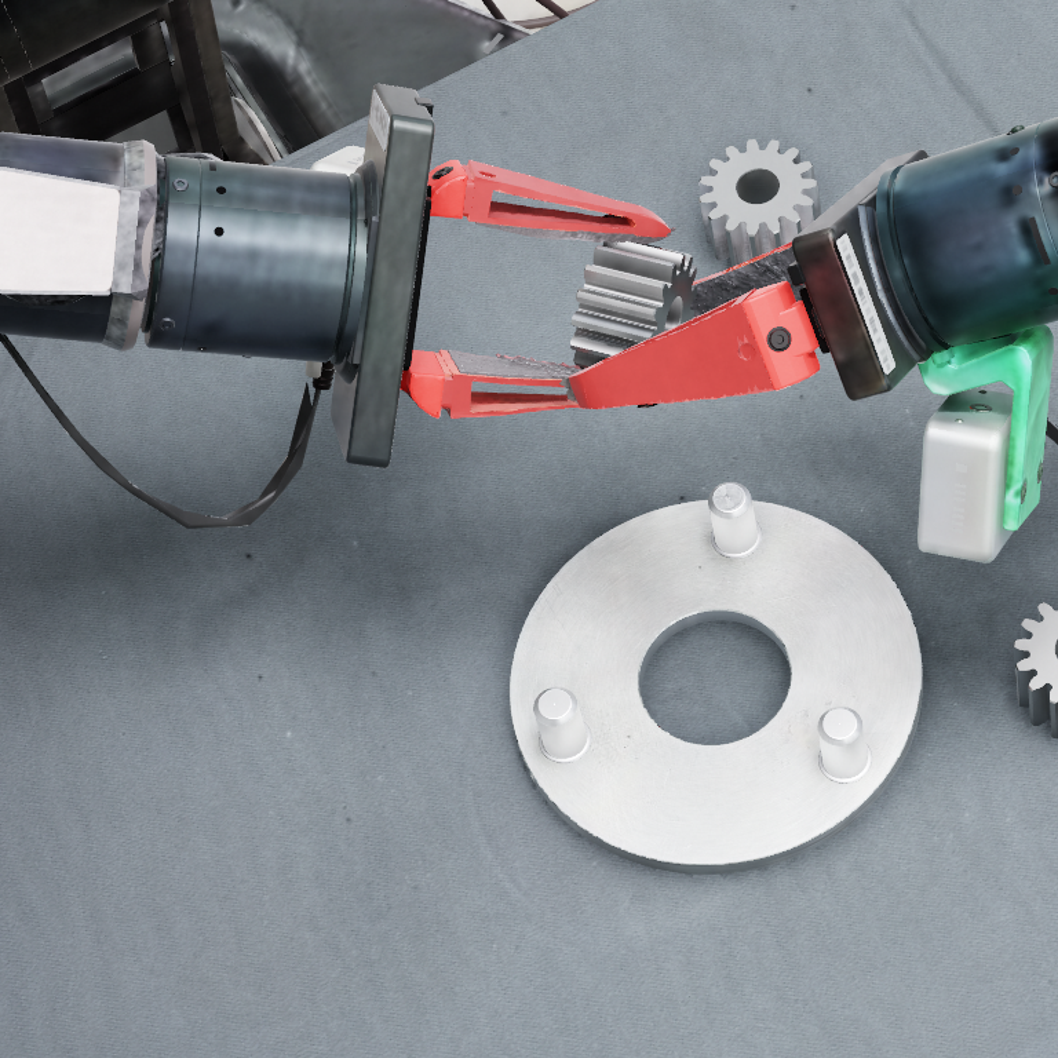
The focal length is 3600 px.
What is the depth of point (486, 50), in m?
2.080
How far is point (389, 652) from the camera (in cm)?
121.9
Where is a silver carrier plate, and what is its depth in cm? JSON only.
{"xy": [799, 784], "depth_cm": 116.8}
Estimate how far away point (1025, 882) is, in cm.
115.1
